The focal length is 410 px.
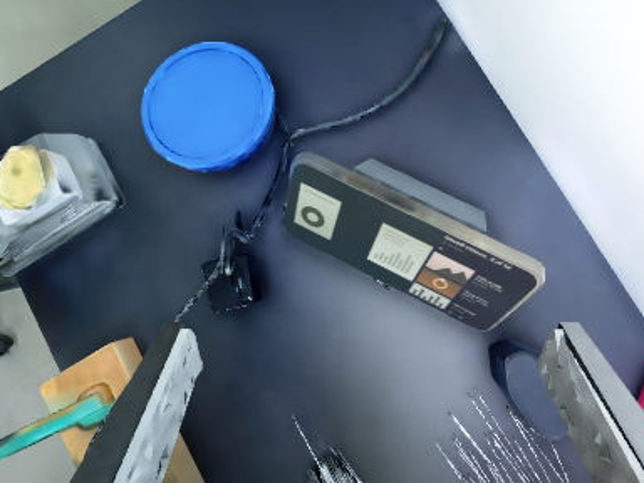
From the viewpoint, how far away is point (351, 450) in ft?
0.972

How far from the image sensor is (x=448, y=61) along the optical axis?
1.000 feet

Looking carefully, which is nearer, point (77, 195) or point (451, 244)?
point (451, 244)

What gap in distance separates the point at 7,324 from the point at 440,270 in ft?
4.740

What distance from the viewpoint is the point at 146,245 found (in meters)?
0.333

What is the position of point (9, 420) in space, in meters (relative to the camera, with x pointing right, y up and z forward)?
(-0.906, -0.520, 1.242)

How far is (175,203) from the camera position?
0.331m

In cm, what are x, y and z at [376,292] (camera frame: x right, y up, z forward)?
(4.1, -3.8, 30.1)

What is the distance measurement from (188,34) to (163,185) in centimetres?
12.6

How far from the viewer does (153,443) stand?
7.8 centimetres

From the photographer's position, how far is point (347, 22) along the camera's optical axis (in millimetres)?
320

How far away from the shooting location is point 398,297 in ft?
0.980

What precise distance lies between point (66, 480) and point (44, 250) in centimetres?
120.0

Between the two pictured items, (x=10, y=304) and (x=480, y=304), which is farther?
(x=10, y=304)

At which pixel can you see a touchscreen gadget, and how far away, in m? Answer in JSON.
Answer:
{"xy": [373, 227], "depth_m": 0.250}

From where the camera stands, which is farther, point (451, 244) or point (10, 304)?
point (10, 304)

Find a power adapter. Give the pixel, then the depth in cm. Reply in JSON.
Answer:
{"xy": [244, 277], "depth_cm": 29.2}

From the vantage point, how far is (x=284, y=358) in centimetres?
30.9

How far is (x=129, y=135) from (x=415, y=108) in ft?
0.755
